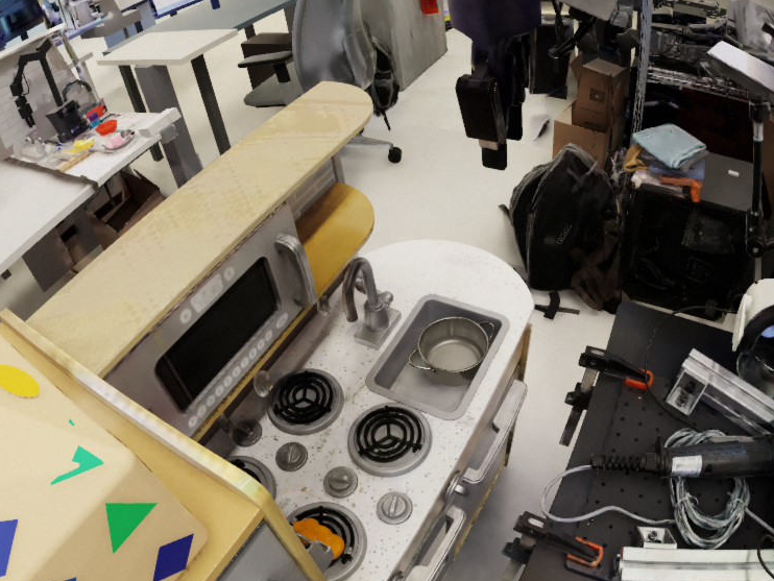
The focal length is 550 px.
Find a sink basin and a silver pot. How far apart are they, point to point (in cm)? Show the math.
Sink basin: pixel (395, 386), depth ≈ 99.8 cm
Silver pot: pixel (460, 348), depth ≈ 103.3 cm
Offset across the image ≈ 14.5 cm
Depth offset = 103.3 - 99.8 = 3.5 cm
Straight-line distance = √(offset across the image² + depth offset²) = √(14.5² + 3.5²) = 14.9 cm
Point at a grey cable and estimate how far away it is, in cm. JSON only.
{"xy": [741, 493], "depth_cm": 49.2}
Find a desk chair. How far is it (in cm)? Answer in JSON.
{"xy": [348, 51], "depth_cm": 205.6}
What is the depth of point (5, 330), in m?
0.51
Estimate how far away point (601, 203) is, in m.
1.58
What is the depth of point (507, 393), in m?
1.01
